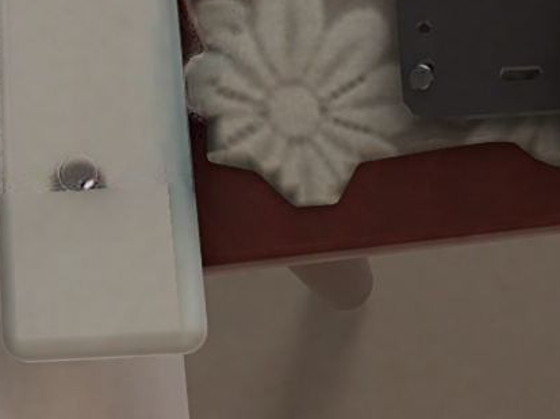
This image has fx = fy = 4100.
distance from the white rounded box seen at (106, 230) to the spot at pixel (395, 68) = 0.13 meters
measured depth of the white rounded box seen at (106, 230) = 1.54 meters
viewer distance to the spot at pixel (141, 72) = 1.54 meters
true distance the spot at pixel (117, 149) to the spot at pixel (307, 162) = 0.07 meters
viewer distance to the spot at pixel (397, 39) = 1.56 meters
